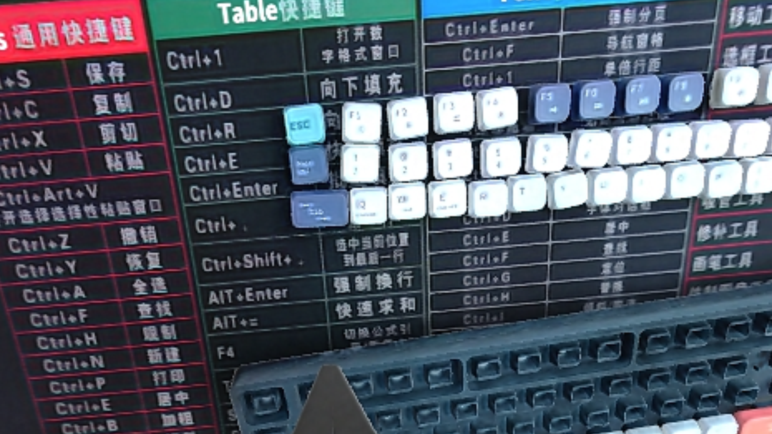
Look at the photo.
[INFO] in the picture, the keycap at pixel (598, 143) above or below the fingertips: above
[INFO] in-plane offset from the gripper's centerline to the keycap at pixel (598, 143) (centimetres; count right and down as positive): +12, -5
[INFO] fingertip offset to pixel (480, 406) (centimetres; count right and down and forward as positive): +8, +8, +6
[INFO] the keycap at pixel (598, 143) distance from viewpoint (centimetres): 17
